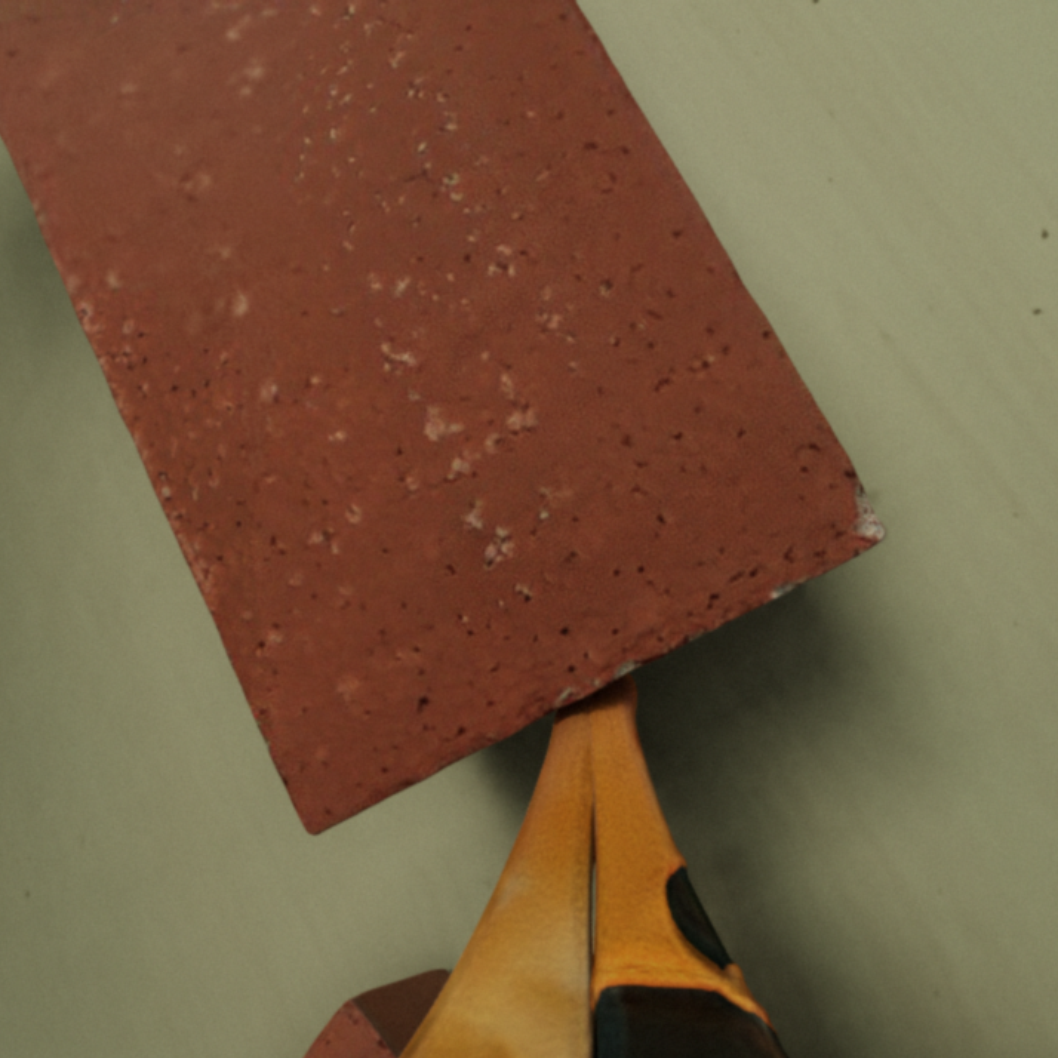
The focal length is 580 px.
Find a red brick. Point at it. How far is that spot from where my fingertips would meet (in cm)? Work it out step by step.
Where the fingertips would meet: at (596, 710), depth ≈ 12.0 cm
Red brick: at (357, 341), depth ≈ 11.1 cm
Ahead = object depth − fingertip depth = 11.1 − 12.0 = -0.9 cm
Right of the fingertips ≈ -4.6 cm
Down from the fingertips ≈ -7.3 cm
Distance = √(ahead² + right² + down²) = √((-0.9)² + (-4.6)² + (-7.3)²) = 8.7 cm
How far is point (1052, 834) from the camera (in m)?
0.152
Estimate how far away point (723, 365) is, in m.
0.102
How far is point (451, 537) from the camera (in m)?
0.106
